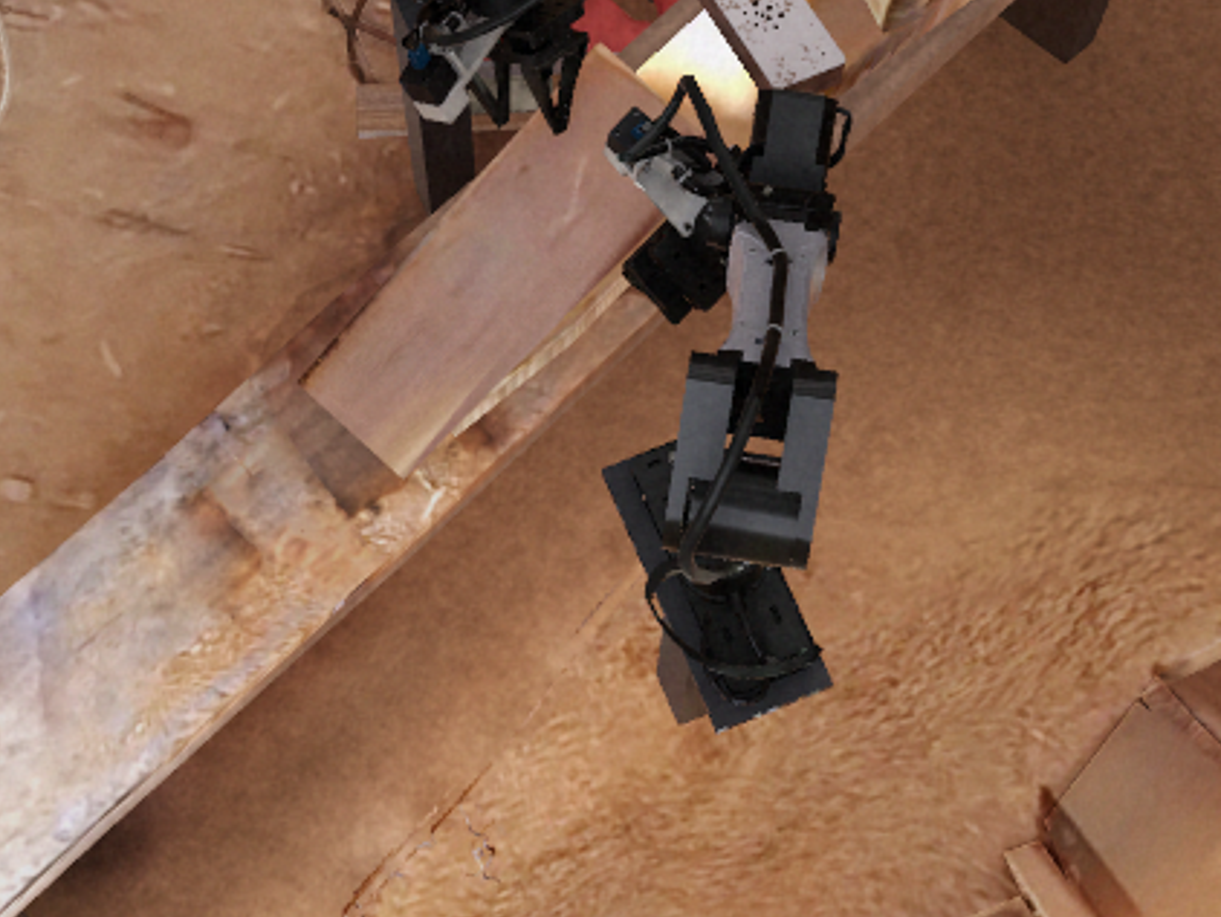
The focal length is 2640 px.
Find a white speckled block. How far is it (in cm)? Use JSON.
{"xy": [773, 30], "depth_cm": 206.8}
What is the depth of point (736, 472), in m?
1.61
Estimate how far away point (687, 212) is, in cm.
191.7
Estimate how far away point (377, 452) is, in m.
2.00
